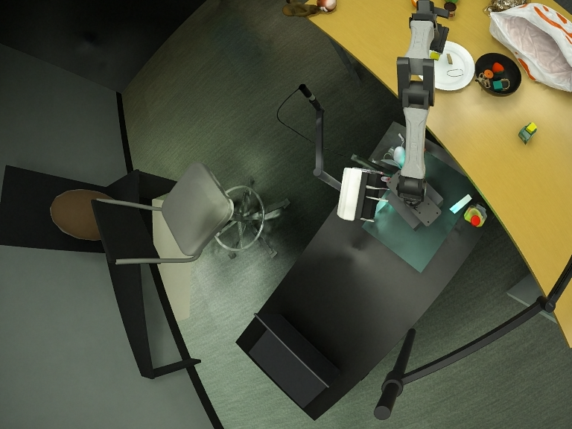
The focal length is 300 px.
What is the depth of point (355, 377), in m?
1.03
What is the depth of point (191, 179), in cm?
165.5
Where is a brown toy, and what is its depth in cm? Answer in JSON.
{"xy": [296, 10], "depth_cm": 117.0}
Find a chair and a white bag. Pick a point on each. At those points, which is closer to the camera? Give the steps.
Chair: at (208, 214), depth: about 155.4 cm
White bag: at (529, 39), depth: about 69.4 cm
Comparison: 69.4 < 155.4
Closer: white bag
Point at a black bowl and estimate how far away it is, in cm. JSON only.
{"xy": [516, 77], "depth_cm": 71.7}
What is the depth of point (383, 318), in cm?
101.9
